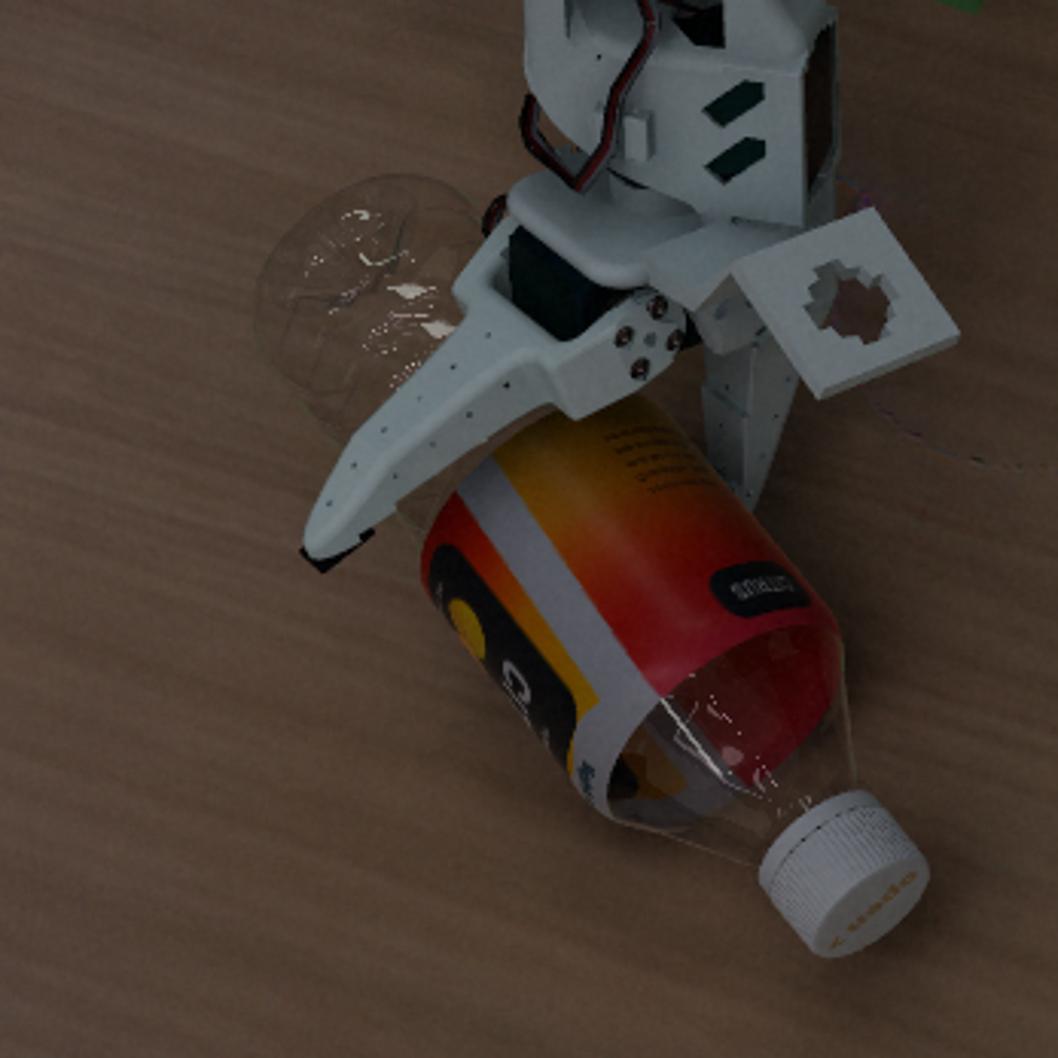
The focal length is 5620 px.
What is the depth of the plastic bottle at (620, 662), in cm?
121.2
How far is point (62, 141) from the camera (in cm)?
134.8
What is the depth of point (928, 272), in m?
1.308
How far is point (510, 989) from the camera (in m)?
1.237
